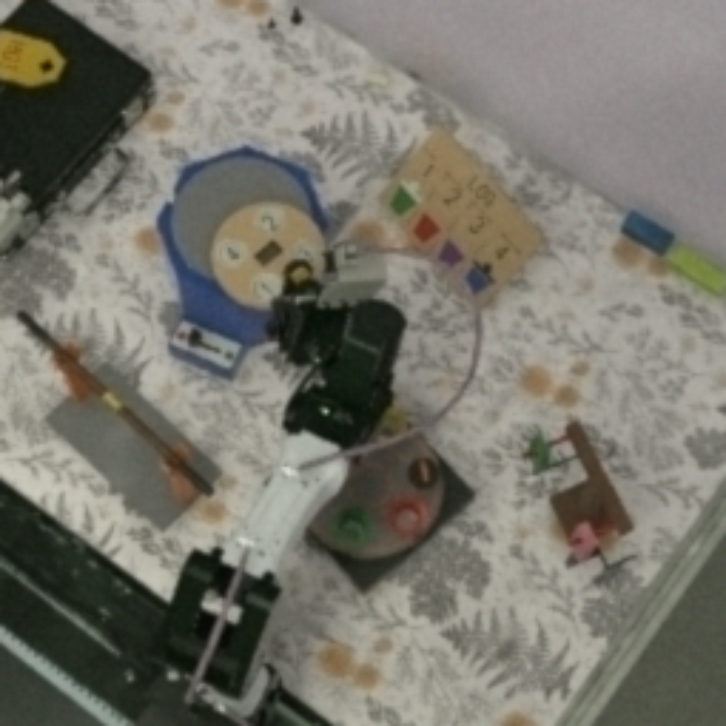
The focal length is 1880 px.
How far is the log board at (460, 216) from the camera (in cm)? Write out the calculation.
True span ≈ 19.6 cm
Opposite edges: (406, 162), (516, 272)
Apparent span = sqrt((516 - 406)^2 + (272 - 162)^2) = 156 px
Depth = focal length * true span / apparent span = 1880 * 19.6 / 156 = 236.2 cm
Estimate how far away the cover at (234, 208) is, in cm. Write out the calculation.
True span ≈ 15.8 cm
Opposite edges: (176, 249), (287, 172)
Apparent span = sqrt((287 - 176)^2 + (249 - 172)^2) = 135 px
Depth = focal length * true span / apparent span = 1880 * 15.8 / 135 = 220.0 cm
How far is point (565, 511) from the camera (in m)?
2.161
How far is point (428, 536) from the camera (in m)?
2.143
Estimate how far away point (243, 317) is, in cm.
215.8
